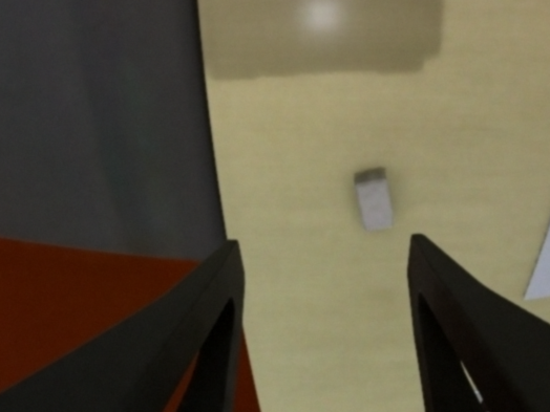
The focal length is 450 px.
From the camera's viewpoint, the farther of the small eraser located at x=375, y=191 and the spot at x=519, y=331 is the small eraser located at x=375, y=191.
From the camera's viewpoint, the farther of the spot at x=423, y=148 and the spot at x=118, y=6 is the spot at x=118, y=6.
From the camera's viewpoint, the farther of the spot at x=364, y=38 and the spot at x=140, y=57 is the spot at x=140, y=57.
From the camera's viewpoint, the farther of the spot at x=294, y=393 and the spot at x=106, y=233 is the spot at x=106, y=233.
